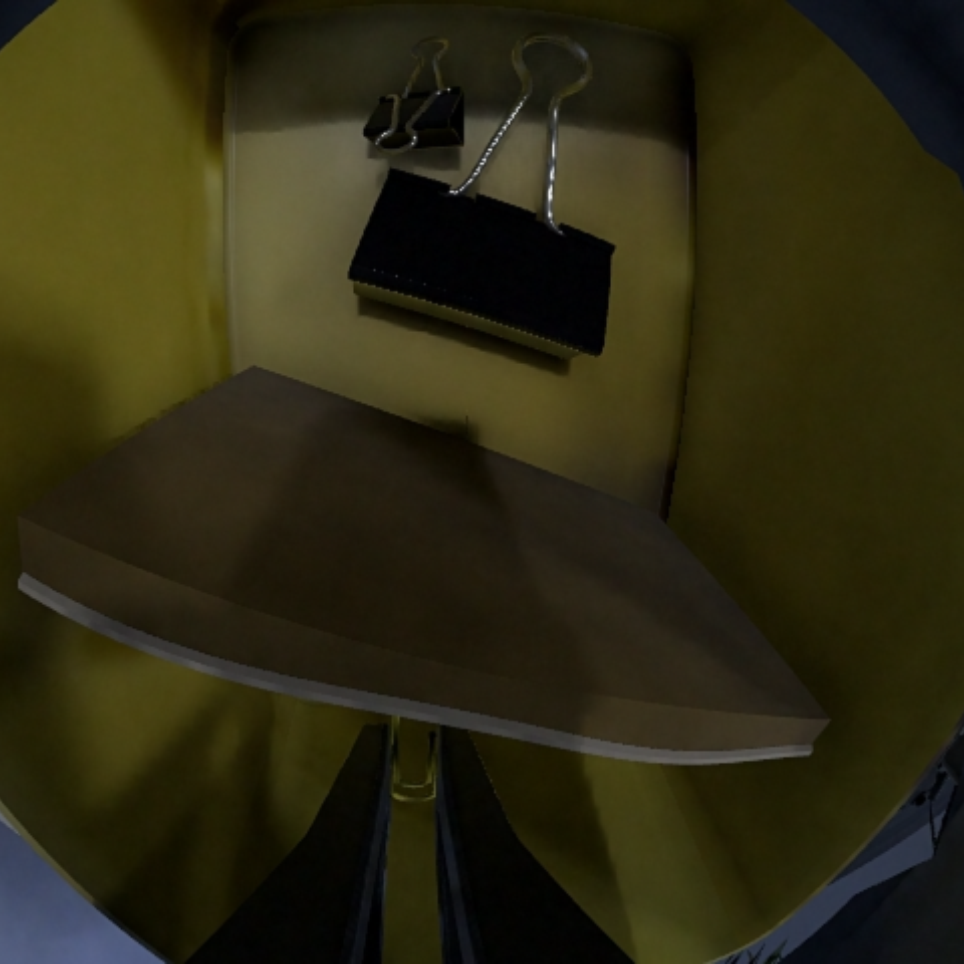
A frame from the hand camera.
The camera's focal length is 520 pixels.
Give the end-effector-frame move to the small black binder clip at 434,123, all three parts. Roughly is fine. The fingertips need to go 0 inches to the right, 4 inches up and 2 inches forward.
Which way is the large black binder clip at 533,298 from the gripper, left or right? Pretty sure it's right.
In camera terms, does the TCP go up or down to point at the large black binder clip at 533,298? The gripper should go up.
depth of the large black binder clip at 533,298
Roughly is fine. I'd say 4 inches.
